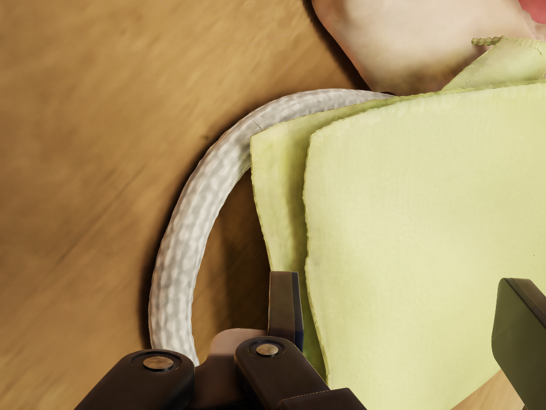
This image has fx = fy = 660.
Operator: How far off is the spot at pixel (55, 137) from the fingertips in each gripper direction?
A) right 3.4 inches, down 1.6 inches and forward 0.6 inches
B) right 3.4 inches, up 1.6 inches and forward 0.6 inches
C) left 3.4 inches, down 1.6 inches and forward 0.6 inches
D) left 3.4 inches, up 1.6 inches and forward 0.6 inches
Robot: D)
Operator: The spot at pixel (41, 153): lateral and vertical shift needed to align the TCP?
A) left 3.5 inches and down 1.5 inches
B) right 3.5 inches and up 1.5 inches
C) right 3.5 inches and down 1.5 inches
D) left 3.5 inches and up 1.5 inches
Robot: D)
Operator: Estimate the distance from the fingertips to the spot at pixel (302, 123).
A) 4.5 inches
B) 2.4 inches
Robot: B)
Operator: By how much should the gripper move forward to bring its tips level with the spot at pixel (41, 153)?
Robot: 0.5 inches
